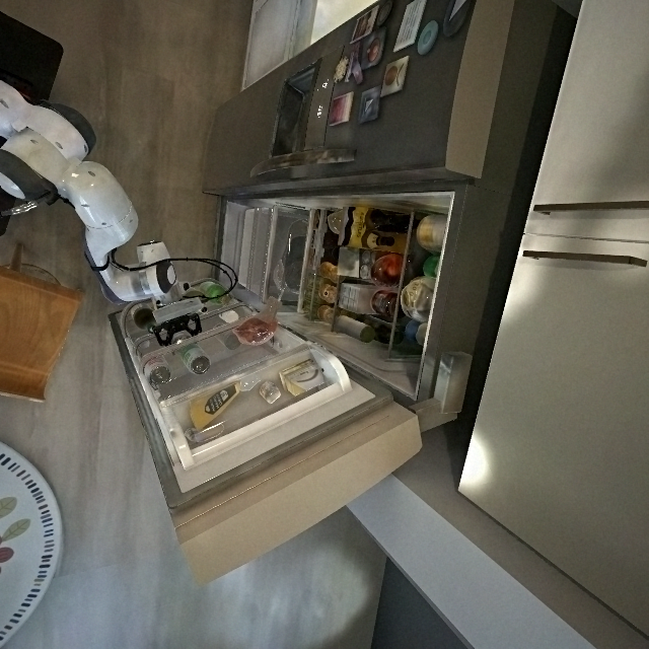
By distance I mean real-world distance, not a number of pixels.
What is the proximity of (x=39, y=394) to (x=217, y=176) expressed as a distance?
1.13 m

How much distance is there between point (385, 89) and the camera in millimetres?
938

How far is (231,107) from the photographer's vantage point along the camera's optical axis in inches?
76.42

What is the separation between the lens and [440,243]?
3.769ft

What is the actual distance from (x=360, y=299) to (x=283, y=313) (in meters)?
0.44

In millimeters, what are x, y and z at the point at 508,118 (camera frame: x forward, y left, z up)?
(901, -366, 411)

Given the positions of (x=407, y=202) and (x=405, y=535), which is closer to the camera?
(x=405, y=535)

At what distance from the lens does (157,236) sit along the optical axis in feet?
7.41

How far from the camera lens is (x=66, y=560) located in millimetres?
2418

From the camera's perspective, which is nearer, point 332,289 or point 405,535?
point 405,535

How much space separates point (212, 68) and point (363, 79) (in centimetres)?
150.0

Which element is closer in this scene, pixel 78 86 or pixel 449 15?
pixel 449 15

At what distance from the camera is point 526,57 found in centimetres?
88.9

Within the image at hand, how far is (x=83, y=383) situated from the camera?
225.3 centimetres

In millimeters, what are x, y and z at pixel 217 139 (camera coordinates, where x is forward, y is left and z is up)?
(2046, 484, 837)

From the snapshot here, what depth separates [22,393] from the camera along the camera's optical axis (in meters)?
1.53

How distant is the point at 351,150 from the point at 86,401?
1934mm
